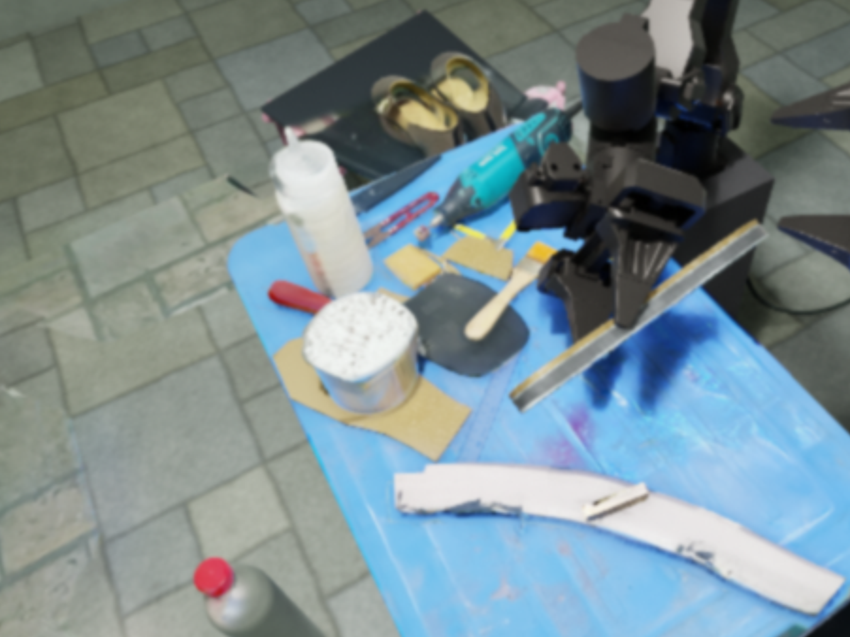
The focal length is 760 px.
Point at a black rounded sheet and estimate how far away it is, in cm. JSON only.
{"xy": [511, 332], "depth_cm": 75.2}
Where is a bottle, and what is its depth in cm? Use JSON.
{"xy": [255, 626], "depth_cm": 85.5}
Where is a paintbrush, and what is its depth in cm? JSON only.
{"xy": [474, 332], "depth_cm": 74.6}
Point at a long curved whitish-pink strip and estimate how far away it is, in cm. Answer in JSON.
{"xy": [737, 551], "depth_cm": 59.7}
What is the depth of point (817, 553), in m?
0.60
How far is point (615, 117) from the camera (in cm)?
56.9
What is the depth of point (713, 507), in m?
0.64
